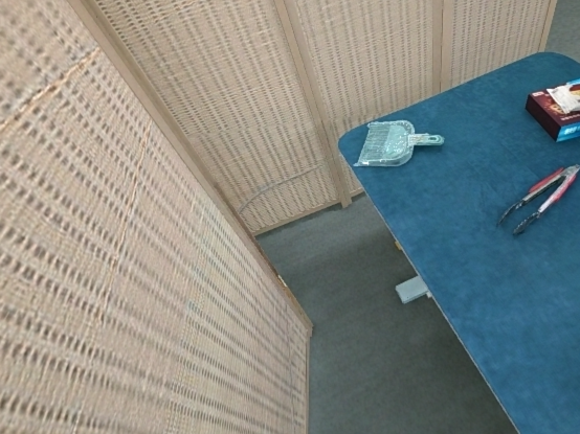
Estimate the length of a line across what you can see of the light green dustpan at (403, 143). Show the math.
Actual size ≈ 19.9 cm
Edges: (364, 143), (442, 143)
Size in pixels = 442 - 364 = 78 px
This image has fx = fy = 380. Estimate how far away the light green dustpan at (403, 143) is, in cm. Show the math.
Distance = focal length * actual size / size in pixels = 380 * 19.9 / 78 = 96.9 cm
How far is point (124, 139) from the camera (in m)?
0.533
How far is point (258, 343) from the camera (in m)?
0.913
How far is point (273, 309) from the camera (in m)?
1.065
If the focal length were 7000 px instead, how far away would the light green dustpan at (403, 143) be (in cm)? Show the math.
Distance = focal length * actual size / size in pixels = 7000 * 19.9 / 78 = 1785.9 cm
